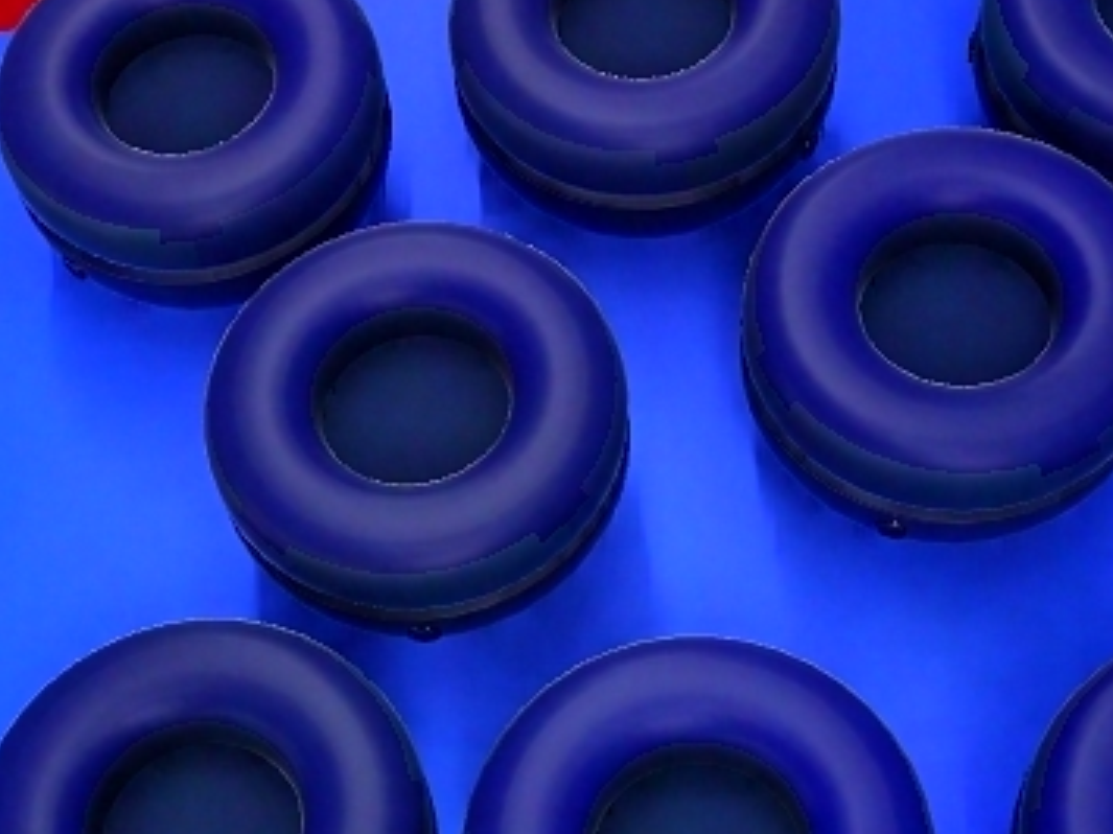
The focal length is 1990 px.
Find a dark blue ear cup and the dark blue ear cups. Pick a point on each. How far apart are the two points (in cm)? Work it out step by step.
Dark blue ear cup: at (503, 434), depth ≈ 36.7 cm
Dark blue ear cups: at (117, 158), depth ≈ 39.4 cm
Gap across the image ≈ 9.6 cm
Depth gap = 39.4 - 36.7 = 2.7 cm
Distance = sqrt(gap across the image^2 + depth gap^2) = sqrt(9.6^2 + 2.7^2) = 10.0 cm
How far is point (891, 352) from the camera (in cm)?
37.8
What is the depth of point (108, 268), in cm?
40.5
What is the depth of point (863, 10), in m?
0.451
